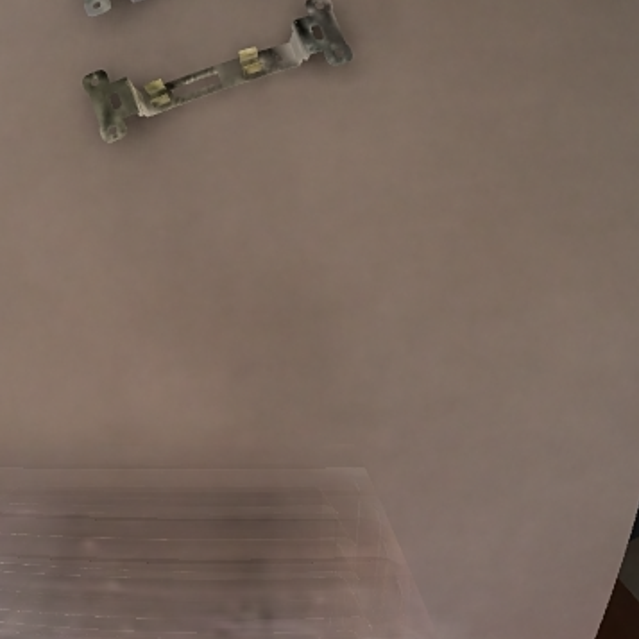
Operator: Which one is closer to the lens, the surface at (206, 31) or the surface at (469, 480), in this image? Reply in plain English.
Robot: Of the surface at (206, 31) and the surface at (469, 480), nearest the camera position is the surface at (206, 31).
Operator: Let me know the depth of the surface at (126, 24). Reply in plain English.
Robot: The surface at (126, 24) has a depth from the camera of 224 millimeters.
Operator: Along the viewing direction, how far away is the surface at (237, 262)? Reply in plain English.
Robot: The depth of the surface at (237, 262) is 246 millimeters.
Operator: what depth is the surface at (525, 161) at
Reply in plain English.
Robot: Relative to the camera, the surface at (525, 161) sits at a depth of 253 millimeters.
Operator: If I drew a straight line from the surface at (392, 380) to the surface at (525, 161), how long would it be? Reply in plain English.
Robot: The 3D distance between the surface at (392, 380) and the surface at (525, 161) comes to 119 millimeters.
Operator: distance camera the surface at (392, 380)
Reply in plain English.
Robot: The camera sees the surface at (392, 380) at a depth of 261 millimeters.
